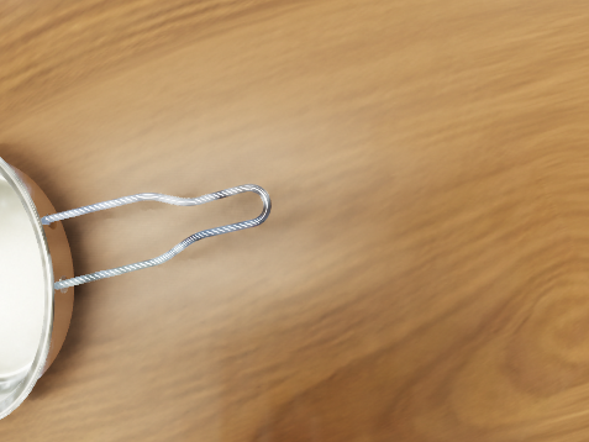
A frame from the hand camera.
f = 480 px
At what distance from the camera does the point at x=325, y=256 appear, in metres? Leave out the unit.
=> 0.153
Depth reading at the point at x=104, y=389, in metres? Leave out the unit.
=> 0.153
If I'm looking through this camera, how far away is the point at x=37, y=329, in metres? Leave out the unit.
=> 0.153
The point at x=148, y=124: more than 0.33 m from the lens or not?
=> Nope.
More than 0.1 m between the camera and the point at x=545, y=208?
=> Yep.
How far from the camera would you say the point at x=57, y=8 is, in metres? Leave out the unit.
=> 0.156
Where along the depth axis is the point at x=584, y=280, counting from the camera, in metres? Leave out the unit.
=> 0.151
